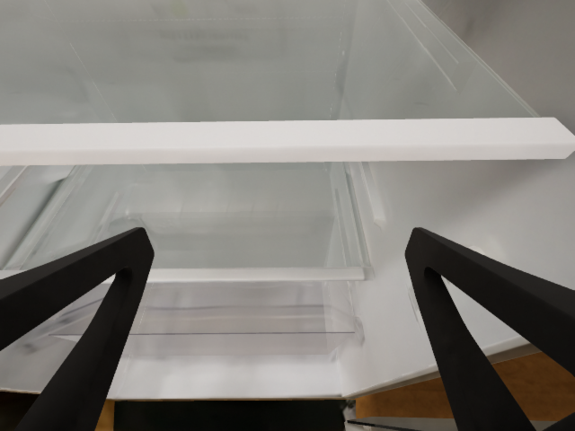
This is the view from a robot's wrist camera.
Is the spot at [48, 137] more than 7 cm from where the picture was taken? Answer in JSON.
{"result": true}

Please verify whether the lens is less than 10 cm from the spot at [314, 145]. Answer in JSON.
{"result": true}

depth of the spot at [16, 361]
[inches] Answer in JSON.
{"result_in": 13.4}

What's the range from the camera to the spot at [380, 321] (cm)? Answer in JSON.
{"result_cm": 29.5}

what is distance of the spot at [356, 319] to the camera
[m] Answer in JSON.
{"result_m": 0.402}

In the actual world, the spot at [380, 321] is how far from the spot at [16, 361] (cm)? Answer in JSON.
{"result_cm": 46.4}

